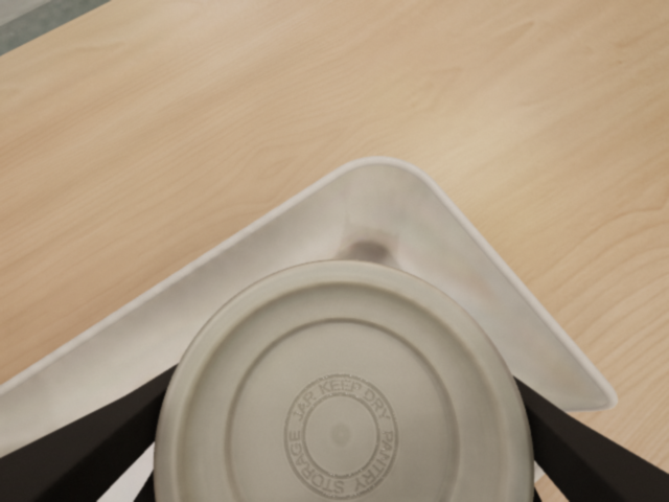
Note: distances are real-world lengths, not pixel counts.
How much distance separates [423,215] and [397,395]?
0.087 metres

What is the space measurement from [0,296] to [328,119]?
0.244m

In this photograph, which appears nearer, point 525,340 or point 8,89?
point 525,340

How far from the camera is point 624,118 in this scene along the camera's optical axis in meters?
0.238

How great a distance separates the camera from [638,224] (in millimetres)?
218

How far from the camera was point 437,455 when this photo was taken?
2.99 inches

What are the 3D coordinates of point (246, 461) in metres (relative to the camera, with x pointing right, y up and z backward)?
(-0.020, -0.048, -0.077)

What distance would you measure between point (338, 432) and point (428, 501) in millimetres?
24

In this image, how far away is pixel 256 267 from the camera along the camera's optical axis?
0.155 meters

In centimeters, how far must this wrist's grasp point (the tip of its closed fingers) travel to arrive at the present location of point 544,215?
18.5

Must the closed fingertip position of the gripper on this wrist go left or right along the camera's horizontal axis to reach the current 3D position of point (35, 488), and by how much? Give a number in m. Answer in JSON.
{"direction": "left", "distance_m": 0.045}

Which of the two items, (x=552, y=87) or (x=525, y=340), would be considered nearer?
(x=525, y=340)

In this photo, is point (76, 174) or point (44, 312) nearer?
point (44, 312)

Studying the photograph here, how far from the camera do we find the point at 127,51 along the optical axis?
0.265 meters

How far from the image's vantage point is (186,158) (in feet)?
0.785

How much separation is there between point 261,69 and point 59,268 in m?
0.197

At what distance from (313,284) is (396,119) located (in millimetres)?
199

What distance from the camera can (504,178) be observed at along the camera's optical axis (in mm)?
229

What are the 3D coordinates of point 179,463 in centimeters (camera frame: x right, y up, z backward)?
(-3.2, -4.4, -7.1)

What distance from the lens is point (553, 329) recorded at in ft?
0.379

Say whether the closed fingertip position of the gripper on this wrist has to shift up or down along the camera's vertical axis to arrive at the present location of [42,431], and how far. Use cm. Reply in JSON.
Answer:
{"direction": "down", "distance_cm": 4.9}

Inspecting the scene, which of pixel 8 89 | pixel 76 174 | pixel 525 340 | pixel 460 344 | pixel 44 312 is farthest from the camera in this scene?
pixel 8 89

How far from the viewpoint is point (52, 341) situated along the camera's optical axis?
209 millimetres

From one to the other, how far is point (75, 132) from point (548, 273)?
33.8 cm

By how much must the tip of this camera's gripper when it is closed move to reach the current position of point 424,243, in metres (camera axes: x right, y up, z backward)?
(0.040, 0.039, -0.054)

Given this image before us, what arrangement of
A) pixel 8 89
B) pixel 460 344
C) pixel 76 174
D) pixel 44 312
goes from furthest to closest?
pixel 8 89, pixel 76 174, pixel 44 312, pixel 460 344

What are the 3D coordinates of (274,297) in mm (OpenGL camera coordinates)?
(-14, -11, -78)
